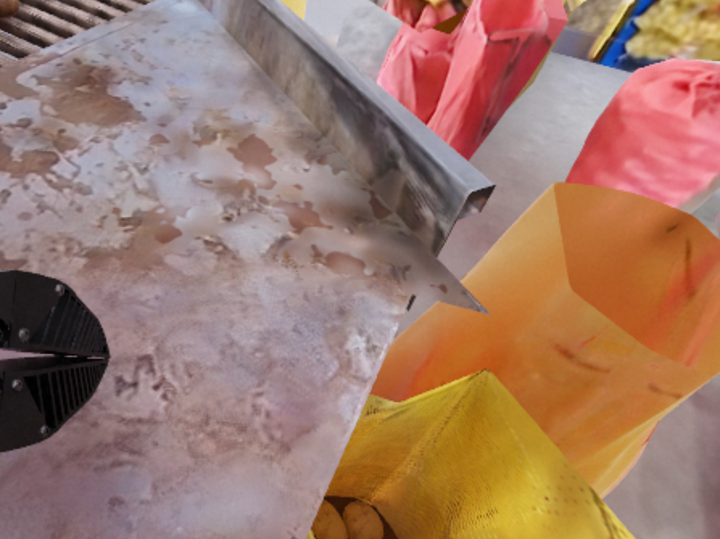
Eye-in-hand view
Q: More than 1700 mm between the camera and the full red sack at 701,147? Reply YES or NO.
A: NO
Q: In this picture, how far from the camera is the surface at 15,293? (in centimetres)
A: 9.9 cm.
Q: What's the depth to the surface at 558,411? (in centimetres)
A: I'd say 46.9 cm.
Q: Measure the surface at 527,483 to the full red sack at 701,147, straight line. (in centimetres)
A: Roughly 102.5 cm in a straight line.
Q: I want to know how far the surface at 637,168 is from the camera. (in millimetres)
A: 1177 mm or so.
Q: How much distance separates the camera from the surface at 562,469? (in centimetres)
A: I'd estimate 32.3 cm.
